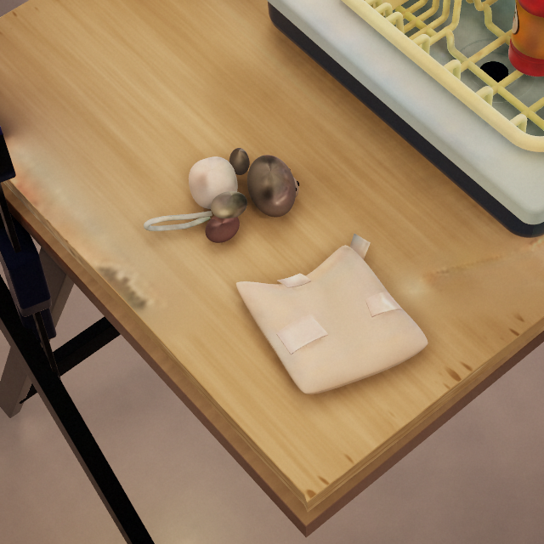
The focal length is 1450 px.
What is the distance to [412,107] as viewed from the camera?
0.78m

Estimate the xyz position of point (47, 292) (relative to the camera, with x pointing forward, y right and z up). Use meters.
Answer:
(0.926, -0.144, -0.013)

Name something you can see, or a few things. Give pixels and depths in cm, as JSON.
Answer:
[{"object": "toy sink", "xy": [459, 148], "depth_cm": 76.0}, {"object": "yellow dish rack", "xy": [417, 52], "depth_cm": 78.7}]

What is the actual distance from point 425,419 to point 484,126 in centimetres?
16.0

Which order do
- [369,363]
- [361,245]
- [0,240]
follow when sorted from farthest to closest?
[0,240]
[361,245]
[369,363]

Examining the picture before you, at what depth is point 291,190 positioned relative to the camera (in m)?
0.83

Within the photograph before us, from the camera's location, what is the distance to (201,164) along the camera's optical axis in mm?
833

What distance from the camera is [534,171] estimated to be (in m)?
0.75

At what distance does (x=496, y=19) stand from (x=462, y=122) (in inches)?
5.47

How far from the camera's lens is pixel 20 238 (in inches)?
35.36

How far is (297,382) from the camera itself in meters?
0.77

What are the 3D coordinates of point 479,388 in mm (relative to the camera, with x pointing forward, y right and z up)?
(796, 114, -64)

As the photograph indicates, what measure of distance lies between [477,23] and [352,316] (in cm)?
21.7

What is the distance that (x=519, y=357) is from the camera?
31.82 inches

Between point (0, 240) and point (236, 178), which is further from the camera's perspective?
point (0, 240)

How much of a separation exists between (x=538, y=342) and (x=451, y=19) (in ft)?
0.69

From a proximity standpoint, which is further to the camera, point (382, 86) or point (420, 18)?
point (420, 18)

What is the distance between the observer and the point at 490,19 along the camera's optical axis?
2.832 feet
